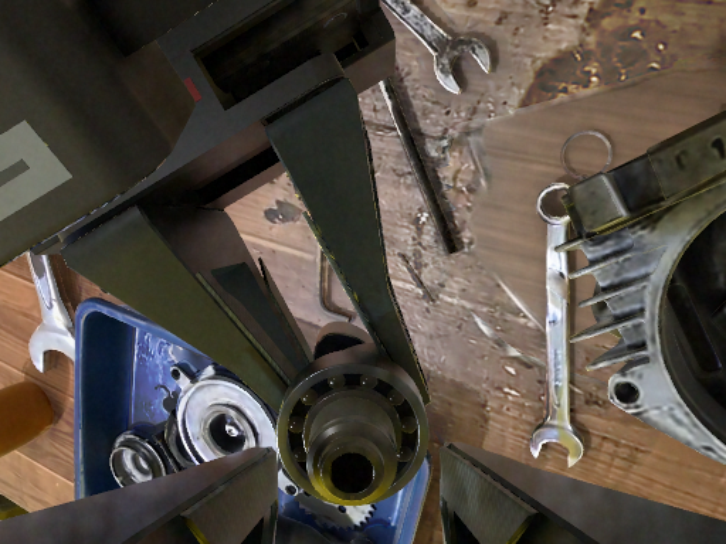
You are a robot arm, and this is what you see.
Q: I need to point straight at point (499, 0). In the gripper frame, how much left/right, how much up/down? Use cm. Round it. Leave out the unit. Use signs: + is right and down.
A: +7, -14
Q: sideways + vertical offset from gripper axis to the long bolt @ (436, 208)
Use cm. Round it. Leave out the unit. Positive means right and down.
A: +4, -4
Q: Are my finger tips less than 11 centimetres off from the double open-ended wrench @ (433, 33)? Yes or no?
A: No
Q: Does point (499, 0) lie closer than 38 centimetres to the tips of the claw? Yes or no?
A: Yes
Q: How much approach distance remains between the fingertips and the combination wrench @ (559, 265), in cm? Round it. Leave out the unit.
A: 20
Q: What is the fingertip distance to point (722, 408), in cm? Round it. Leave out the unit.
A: 14
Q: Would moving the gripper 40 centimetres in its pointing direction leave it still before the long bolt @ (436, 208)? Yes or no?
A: No
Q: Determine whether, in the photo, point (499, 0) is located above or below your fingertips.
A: Above
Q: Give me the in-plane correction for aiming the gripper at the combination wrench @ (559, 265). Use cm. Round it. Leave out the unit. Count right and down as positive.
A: +10, -1
